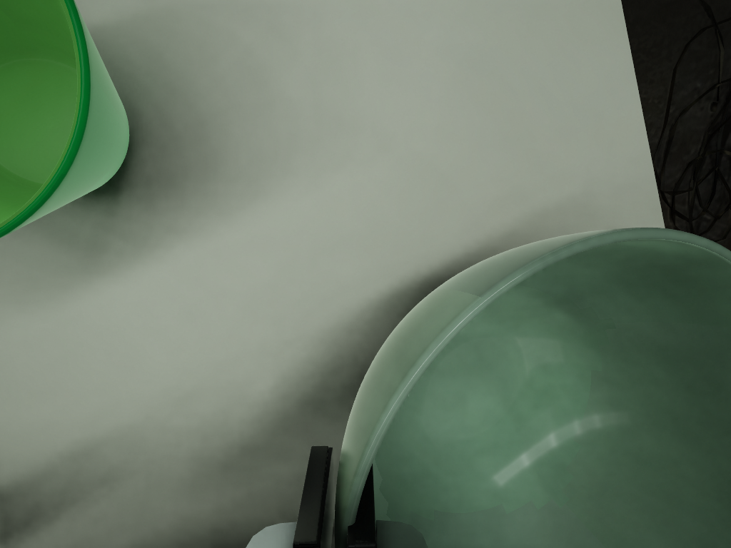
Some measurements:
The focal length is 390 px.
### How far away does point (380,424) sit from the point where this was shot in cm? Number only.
9.0

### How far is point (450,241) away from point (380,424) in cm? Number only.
11.9

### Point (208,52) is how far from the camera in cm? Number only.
14.8

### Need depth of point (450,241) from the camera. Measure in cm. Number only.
19.1

